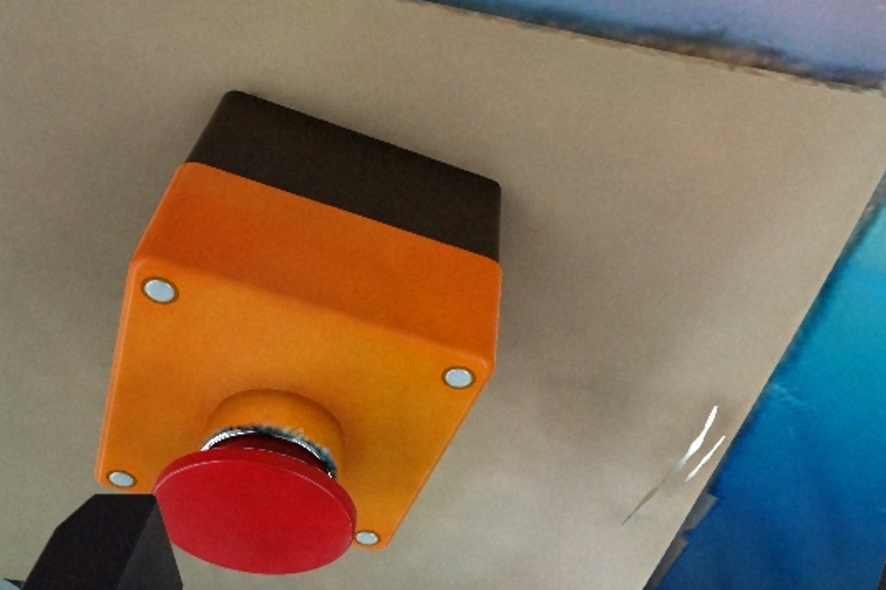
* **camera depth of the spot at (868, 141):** 0.203 m
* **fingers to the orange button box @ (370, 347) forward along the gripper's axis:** 0.065 m
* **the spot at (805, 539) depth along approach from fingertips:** 0.156 m
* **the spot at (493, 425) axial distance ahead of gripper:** 0.139 m
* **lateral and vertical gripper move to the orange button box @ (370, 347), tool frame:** 0.028 m to the left, 0.020 m down
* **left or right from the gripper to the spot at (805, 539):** Right
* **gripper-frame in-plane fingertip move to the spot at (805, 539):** 0.111 m to the right, 0.179 m down
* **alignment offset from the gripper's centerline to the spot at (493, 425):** 0.006 m to the left, 0.107 m down
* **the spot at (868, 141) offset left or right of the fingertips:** 0.083 m to the right
